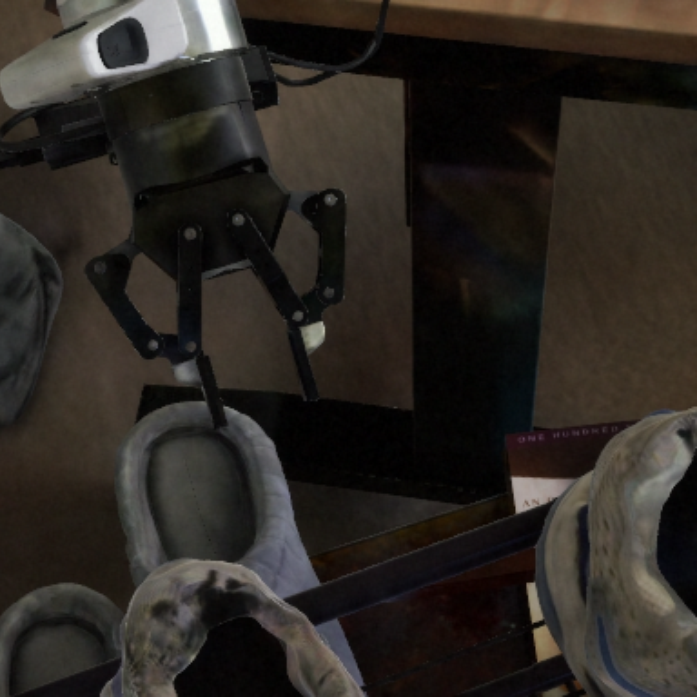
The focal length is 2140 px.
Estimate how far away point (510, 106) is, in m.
1.42
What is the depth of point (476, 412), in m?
1.80
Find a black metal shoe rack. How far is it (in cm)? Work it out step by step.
Location: (451, 559)
Edges: (419, 548), (433, 584)
Size in pixels = sqrt((433 - 419)**2 + (584 - 548)**2) = 39 px
True size ~ 1.4 cm
Depth = focal length * true size / size in pixels = 2140 * 1.4 / 39 = 76.8 cm
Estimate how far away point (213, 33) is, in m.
1.06
